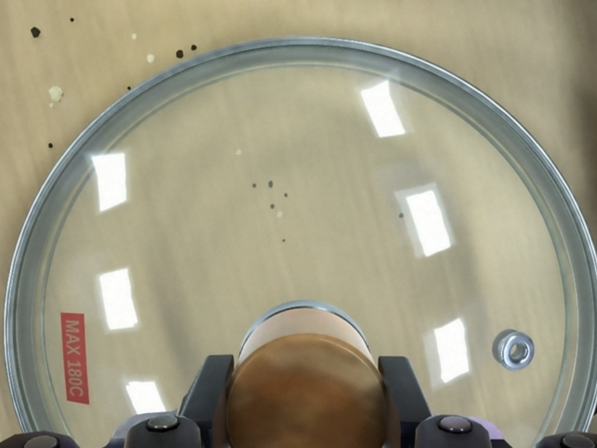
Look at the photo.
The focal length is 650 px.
(1) quick q: the spot at pixel (332, 412) under 0.3 m from the cam?
Solution: Yes
(2) What's the straight distance from the spot at pixel (270, 387) over to the spot at pixel (361, 427)? Roughly is fine.
Solution: 0.02 m
(3) What distance is the spot at pixel (270, 387) from the camera at? Roughly is fine.
Solution: 0.13 m
(4) Relative to the camera, is the spot at pixel (210, 415) farther off than the spot at pixel (74, 364)?
Solution: No
(5) What depth would a depth sensor at the camera report for the spot at pixel (412, 427)? Roughly is fine.
Solution: 0.12 m
(6) Is the separation between the spot at pixel (361, 427) and the camera under 0.2 m?
Solution: Yes
(7) How far is the spot at pixel (335, 405) from me, looking through this camera? Roughly is fine.
Solution: 0.14 m
